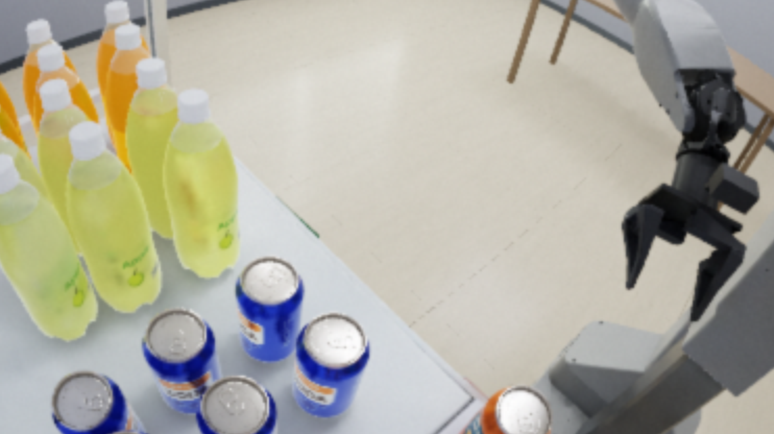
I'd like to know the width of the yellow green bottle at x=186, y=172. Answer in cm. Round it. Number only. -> 8
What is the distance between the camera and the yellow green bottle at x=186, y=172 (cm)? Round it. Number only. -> 47
